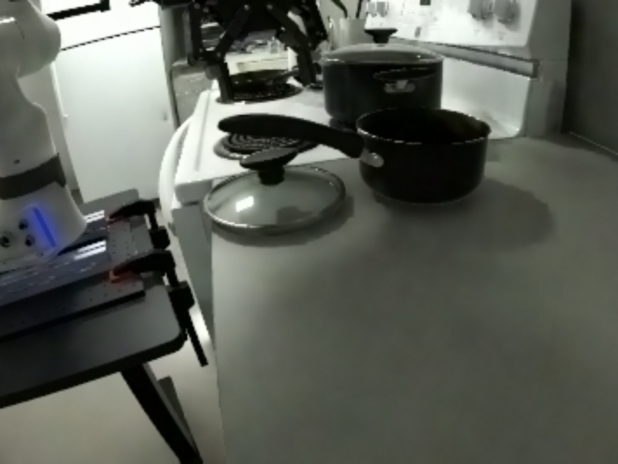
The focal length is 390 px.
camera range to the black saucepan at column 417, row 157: 36.0 cm.
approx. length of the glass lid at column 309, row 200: 15.4 cm.
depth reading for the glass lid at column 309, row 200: 37.9 cm.
